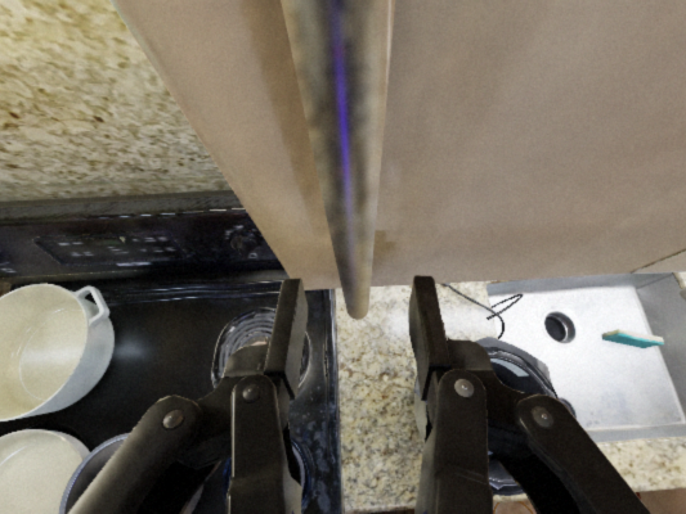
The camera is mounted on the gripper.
Q1. Next: depth of the cream pot at (52, 351) minus depth of the point at (406, 9). (in centimeters) No need to be exact.
A1. 69

Q2. does the point at (621, 224) sit further than 8 centimetres away from the lens
Yes or no?
A2. yes

Q3. What's the distance to the point at (268, 338) from the camera position (centimeters)? No need to be exact.
A3. 78

Q4. Compared to the point at (485, 28), how much farther from the lens is the point at (463, 198) (centimeters)? No need to be exact.
A4. 6

Q5. Estimate the real-world distance between the point at (282, 352) and the cream pot at (52, 351). (in centimeters) No need to be exact.
A5. 92

Q6. In this image, which is closer: the point at (377, 392) or the point at (282, 352)?
A6. point at (282, 352)

Q7. Please determine how far apart the point at (621, 224) and the point at (406, 9) are. (in centimeters) No need to be exact.
A7. 16

Q8. In the actual world, the point at (485, 28) is how far from the point at (377, 392) (centimeters)? No need to be exact.
A8. 78

